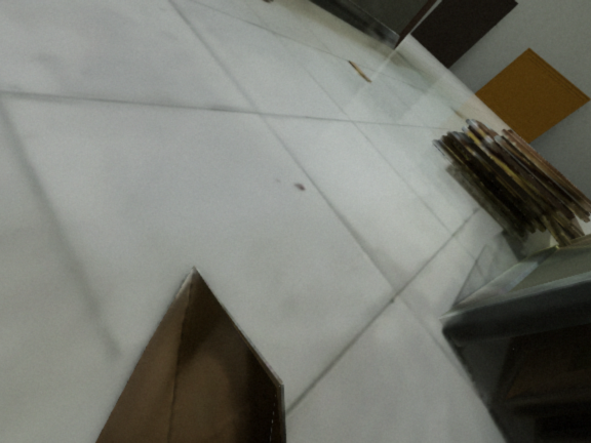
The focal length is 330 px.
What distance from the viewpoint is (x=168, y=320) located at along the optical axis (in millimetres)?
203

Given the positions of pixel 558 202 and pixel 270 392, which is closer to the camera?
pixel 270 392

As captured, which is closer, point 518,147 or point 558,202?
point 518,147

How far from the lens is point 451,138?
3.531ft

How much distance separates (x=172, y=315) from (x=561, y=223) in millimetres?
1104

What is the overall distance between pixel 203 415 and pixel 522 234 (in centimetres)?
106.2

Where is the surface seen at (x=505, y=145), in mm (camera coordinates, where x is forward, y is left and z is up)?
(948, -558, 206)

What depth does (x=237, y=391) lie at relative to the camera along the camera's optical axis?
209 millimetres

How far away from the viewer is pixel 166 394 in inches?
7.04

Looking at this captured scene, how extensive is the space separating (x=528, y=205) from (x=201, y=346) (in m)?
1.110

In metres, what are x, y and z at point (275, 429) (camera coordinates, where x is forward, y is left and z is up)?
(0.207, 0.013, -0.131)

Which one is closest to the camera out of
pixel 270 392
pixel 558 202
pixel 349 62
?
pixel 270 392

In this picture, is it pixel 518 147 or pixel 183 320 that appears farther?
pixel 518 147

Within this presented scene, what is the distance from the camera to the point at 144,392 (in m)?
0.173

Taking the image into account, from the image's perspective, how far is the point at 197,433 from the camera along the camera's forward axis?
0.180 metres

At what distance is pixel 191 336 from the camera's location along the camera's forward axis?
0.677 ft

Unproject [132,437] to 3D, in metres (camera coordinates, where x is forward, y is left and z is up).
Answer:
(0.159, 0.083, -0.110)

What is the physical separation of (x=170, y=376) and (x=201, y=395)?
22 mm

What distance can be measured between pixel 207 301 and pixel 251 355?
0.161 feet

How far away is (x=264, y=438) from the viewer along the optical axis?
20.3 centimetres

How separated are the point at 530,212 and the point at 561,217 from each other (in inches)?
2.61

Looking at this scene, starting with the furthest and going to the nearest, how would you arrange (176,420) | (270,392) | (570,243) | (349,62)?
(349,62), (570,243), (270,392), (176,420)

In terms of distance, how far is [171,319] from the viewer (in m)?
0.204
